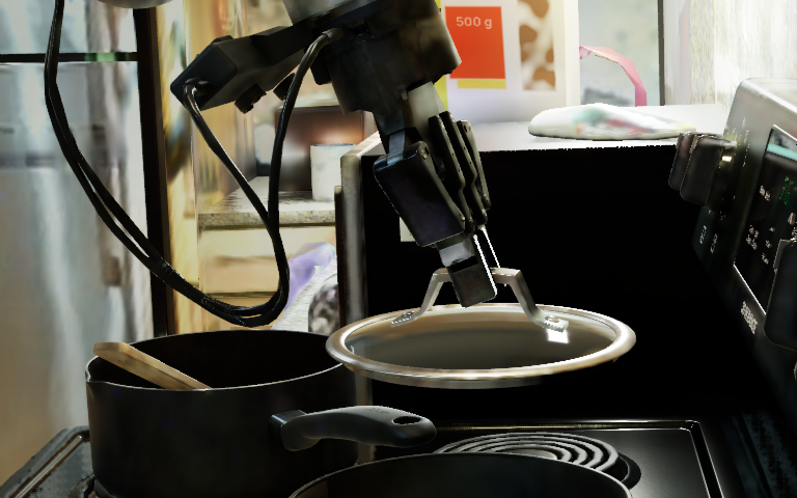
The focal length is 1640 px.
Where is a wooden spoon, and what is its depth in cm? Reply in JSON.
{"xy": [147, 367], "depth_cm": 110.8}
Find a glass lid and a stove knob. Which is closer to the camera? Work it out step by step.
Glass lid: at (419, 351), depth ≈ 89.7 cm
Stove knob: at (703, 186), depth ≈ 122.0 cm
Comparison: 89.7 < 122.0
Closer: glass lid
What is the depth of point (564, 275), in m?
1.446
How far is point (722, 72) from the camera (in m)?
2.268
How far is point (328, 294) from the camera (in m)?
1.867
